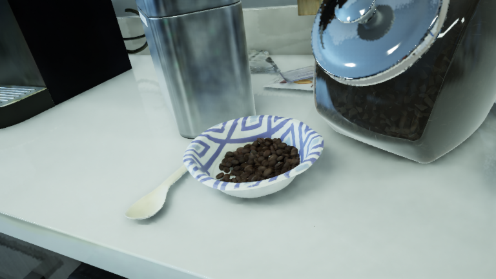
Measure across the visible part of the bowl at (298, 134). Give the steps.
True size ≈ 14.4 cm
Opposite edges: (189, 172), (323, 138)
Apparent size = √((323 − 189)² + (172 − 138)²) = 138 px
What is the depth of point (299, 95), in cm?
56.6
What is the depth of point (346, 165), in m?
0.379
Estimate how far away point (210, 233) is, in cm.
31.5
